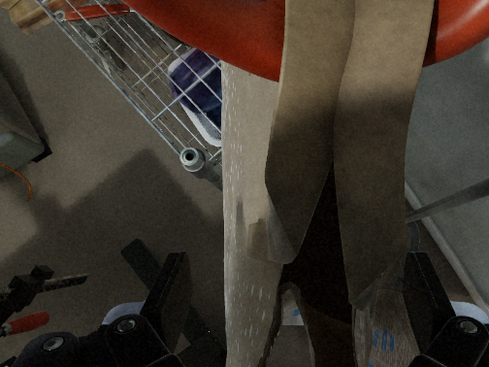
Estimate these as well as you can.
wrist image vertical delta from the tool axis to the surface at [313, 275]:
down by 8.3 inches
sideways offset of the wire rack near [200, 161] from fingertips:
left by 5.1 inches
side shift to align with the surface at [313, 275]:
right by 0.7 inches
sensor-to-wire rack near [200, 161] distance:
20.8 inches
end effector approach distance the surface at [313, 275]:
10.2 inches
